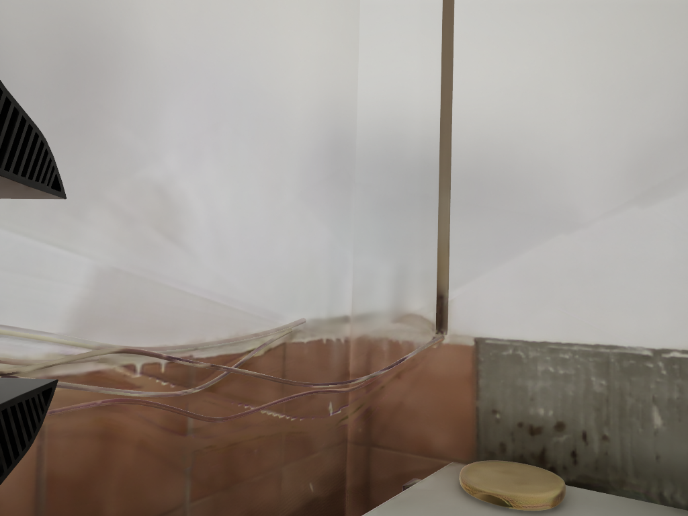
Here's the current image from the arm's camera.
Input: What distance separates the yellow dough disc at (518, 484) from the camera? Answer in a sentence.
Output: That's 0.829 meters.
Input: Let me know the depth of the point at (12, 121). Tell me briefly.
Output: Approximately 0.142 meters.
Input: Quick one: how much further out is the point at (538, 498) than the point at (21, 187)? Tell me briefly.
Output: Estimated 0.631 meters.
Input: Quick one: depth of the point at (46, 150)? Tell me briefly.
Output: 0.156 meters or so.
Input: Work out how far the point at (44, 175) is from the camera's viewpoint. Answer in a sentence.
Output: It's roughly 0.156 meters from the lens.
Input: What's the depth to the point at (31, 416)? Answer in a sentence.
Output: It's 0.153 meters away.
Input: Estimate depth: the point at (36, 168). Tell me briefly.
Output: 0.151 meters.
